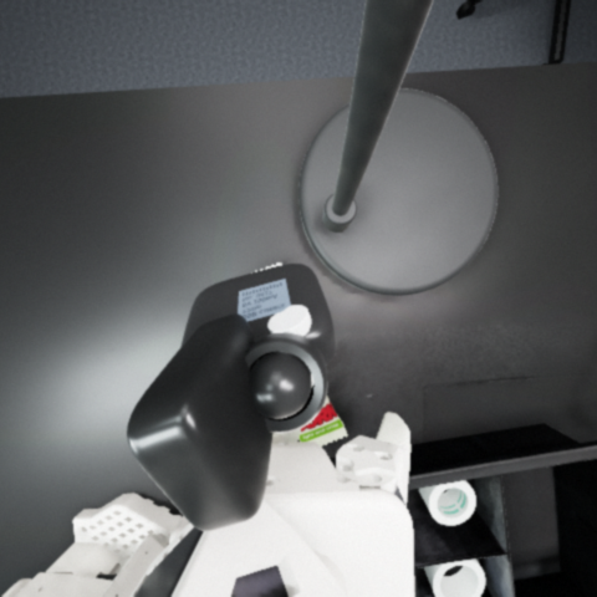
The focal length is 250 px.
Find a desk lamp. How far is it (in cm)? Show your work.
Position in the image: (384, 153)
Edge pixels: (308, 148), (488, 148)
Span in the image = 488 − 308 = 180 px
True span ≈ 14.0 cm
Depth = focal length × true span / span in the image = 250 × 14.0 / 180 = 19.4 cm
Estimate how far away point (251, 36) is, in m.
0.881
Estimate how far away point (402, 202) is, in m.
0.195
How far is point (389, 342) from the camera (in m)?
0.225
